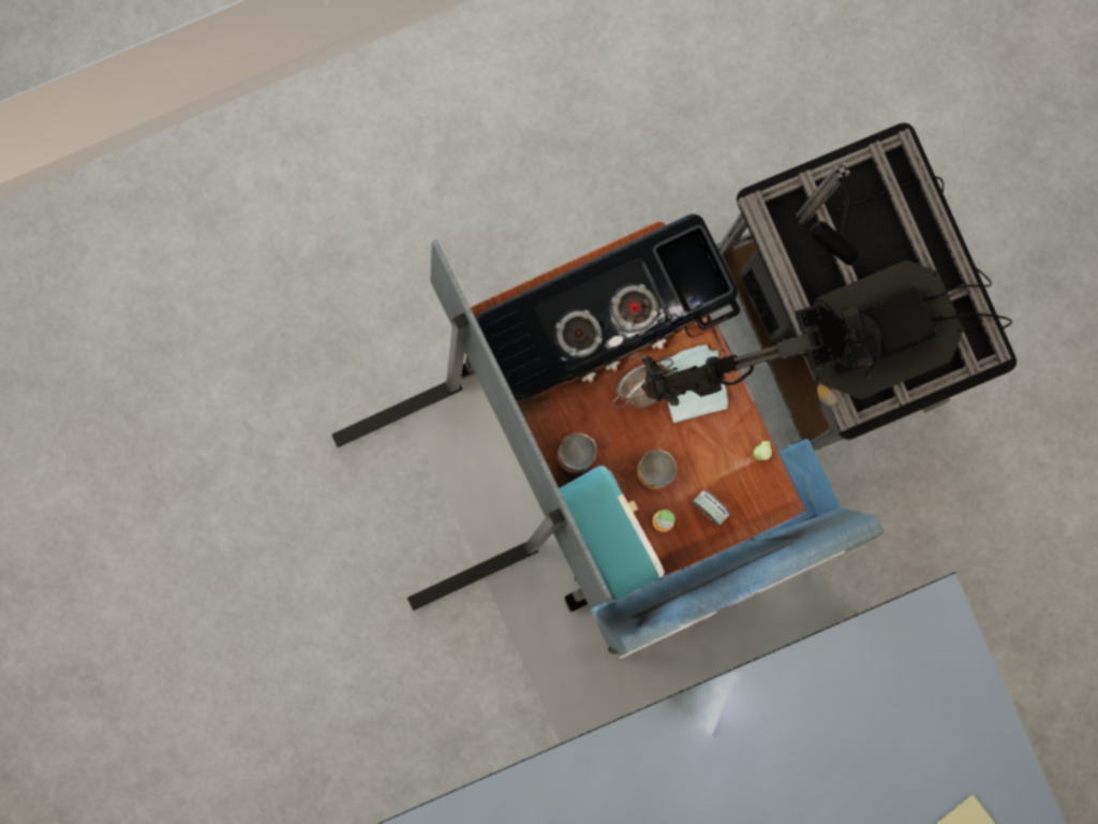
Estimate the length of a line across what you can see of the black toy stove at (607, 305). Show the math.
True span ≈ 18.1 cm
Edge pixels: (587, 263), (630, 353)
Span in pixels = √((630 − 587)² + (353 − 263)²) = 100 px
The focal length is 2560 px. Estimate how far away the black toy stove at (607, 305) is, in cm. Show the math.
Depth = focal length × true span / span in pixels = 2560 × 18.1 / 100 = 463.4 cm
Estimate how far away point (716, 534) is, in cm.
460.4
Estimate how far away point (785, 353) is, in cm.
426.4
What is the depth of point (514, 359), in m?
4.574
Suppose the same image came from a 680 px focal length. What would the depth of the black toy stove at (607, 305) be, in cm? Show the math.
Depth = focal length × true span / span in pixels = 680 × 18.1 / 100 = 123.1 cm
